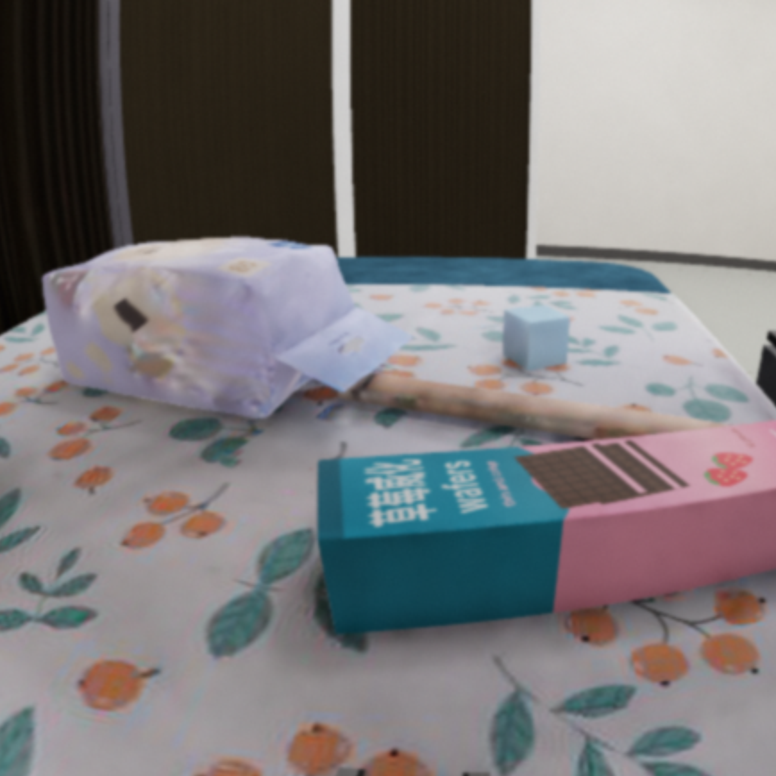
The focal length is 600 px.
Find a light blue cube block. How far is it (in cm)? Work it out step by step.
Pixel: (540, 345)
Edge pixels: (502, 337), (568, 337)
Apparent size = 568 - 502 = 66 px
Real size ≈ 4.9 cm
Depth = focal length · real size / apparent size = 600 · 4.9 / 66 = 44.5 cm
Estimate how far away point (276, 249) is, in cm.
37.6
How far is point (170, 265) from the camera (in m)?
0.339
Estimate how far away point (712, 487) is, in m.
0.207
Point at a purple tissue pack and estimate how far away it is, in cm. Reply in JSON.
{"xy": [215, 320], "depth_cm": 33.2}
